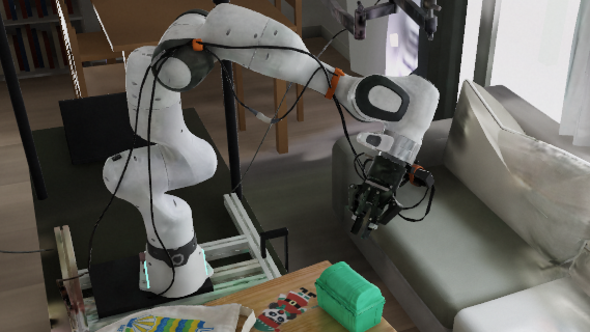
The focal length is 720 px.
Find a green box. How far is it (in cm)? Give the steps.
Pixel: (340, 278)
Edge pixels: (321, 274), (379, 322)
Apparent span = √((379 − 321)² + (322 − 274)²) = 75 px
Actual span ≈ 15.9 cm
Distance from the camera = focal length × actual span / apparent span = 720 × 15.9 / 75 = 152.6 cm
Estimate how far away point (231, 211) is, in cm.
216.9
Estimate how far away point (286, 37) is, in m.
1.421
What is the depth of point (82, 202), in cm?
222.8
